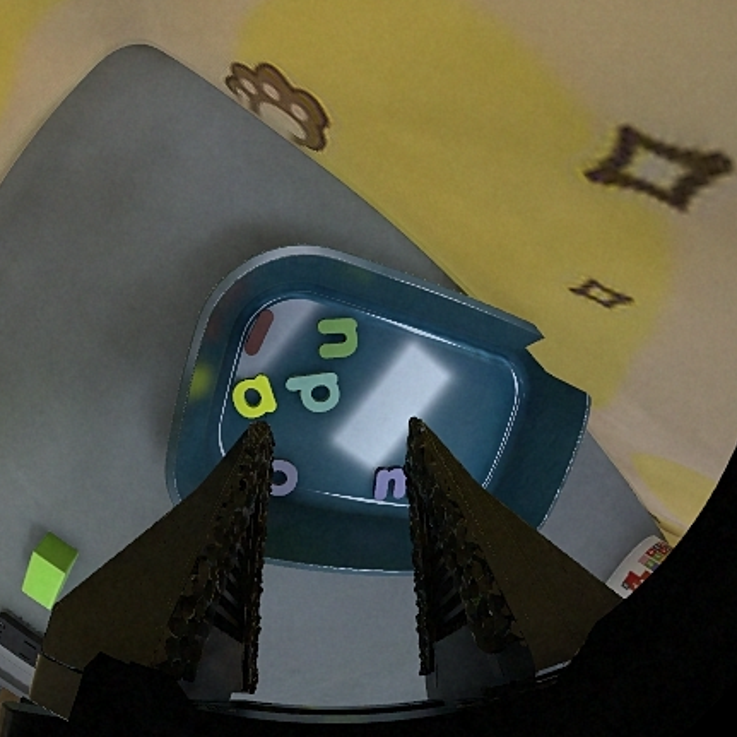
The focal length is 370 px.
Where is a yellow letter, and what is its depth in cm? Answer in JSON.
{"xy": [264, 387], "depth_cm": 21.8}
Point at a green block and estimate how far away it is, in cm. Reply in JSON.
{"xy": [48, 585], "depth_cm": 17.1}
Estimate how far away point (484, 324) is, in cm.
20.5
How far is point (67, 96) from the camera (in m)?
0.180
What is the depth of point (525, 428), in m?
0.255
